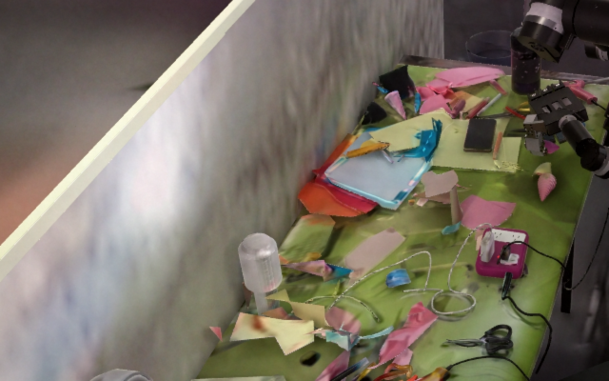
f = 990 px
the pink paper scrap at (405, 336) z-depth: 1.99 meters
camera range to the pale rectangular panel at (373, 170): 2.47 meters
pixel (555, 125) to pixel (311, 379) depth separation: 0.34 meters
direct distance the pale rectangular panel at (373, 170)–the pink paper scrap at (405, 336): 0.59 meters
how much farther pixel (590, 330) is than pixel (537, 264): 0.90 meters
